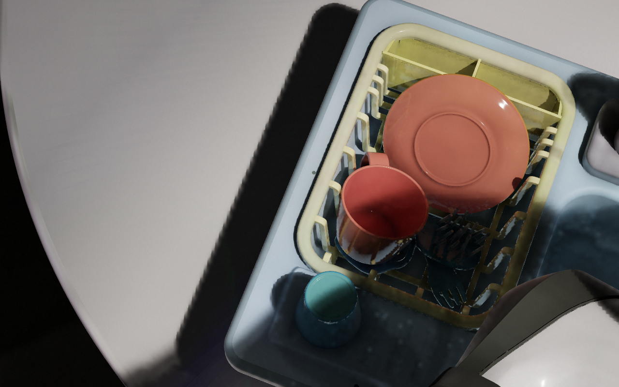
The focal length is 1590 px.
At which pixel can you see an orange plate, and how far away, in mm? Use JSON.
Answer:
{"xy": [433, 120], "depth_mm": 1037}

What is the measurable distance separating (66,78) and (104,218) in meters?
0.109

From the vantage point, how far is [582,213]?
1.050m

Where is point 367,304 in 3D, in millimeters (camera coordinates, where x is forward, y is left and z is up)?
(990, -36, -69)

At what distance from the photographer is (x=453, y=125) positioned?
1035mm

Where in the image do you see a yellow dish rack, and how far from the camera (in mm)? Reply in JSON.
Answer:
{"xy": [542, 110], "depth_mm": 1025}

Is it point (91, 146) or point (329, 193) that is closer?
point (329, 193)

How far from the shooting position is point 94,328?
3.569ft

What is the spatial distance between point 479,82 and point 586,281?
0.333 meters

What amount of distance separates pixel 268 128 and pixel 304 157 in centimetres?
11.4

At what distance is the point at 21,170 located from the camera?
1.119 meters

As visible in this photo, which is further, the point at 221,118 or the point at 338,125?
the point at 221,118

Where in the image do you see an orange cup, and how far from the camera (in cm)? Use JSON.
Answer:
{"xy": [383, 209], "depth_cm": 106.0}

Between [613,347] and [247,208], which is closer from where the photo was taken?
[613,347]

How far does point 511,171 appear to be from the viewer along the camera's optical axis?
1038 mm

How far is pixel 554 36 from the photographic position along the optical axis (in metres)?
1.154

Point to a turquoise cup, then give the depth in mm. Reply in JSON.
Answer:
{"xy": [331, 295], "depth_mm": 937}

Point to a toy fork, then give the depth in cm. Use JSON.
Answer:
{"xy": [439, 275], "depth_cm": 105.0}

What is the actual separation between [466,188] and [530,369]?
38.4 cm

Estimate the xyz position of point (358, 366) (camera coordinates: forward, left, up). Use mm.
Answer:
(978, -30, -106)

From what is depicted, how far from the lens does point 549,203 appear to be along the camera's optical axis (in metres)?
1.015

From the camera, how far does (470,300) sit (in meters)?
1.049
